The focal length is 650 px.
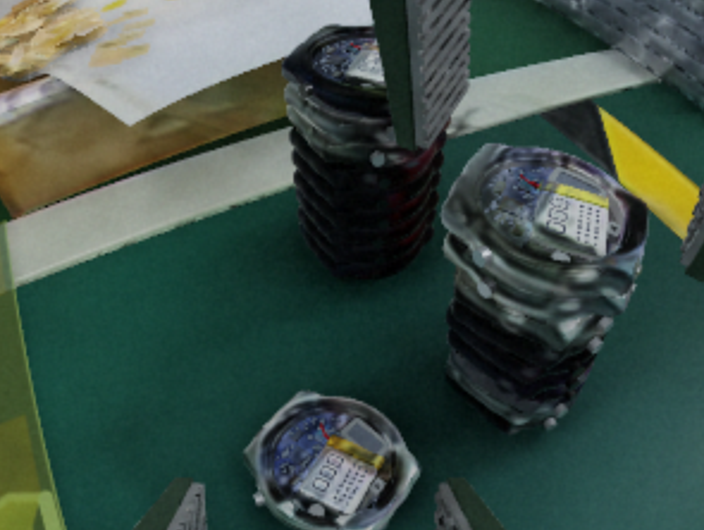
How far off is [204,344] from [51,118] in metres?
0.118

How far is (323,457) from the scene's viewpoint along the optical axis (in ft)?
0.593

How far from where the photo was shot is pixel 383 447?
18.6cm

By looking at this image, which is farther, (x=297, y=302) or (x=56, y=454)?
(x=297, y=302)

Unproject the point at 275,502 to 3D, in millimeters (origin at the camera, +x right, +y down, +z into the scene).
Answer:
(-21, 66, 171)

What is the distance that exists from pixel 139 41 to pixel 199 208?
7.6cm

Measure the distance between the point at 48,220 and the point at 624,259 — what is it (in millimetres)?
228

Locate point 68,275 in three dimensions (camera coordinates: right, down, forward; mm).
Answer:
(-111, 3, 238)

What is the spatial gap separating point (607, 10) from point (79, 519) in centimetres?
40.9

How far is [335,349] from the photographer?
220 millimetres

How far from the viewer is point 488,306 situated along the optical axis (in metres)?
0.149

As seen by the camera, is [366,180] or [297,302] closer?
[366,180]

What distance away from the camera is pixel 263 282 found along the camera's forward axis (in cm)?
23.9

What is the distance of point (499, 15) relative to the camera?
0.417 metres

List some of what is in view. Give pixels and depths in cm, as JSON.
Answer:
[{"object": "silver housing", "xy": [354, 497], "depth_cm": 17.2}, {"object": "white paper", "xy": [237, 8], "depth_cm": 27.9}]

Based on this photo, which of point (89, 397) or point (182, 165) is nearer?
point (89, 397)

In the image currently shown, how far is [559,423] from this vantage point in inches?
7.95

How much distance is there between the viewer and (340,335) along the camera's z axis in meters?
0.224
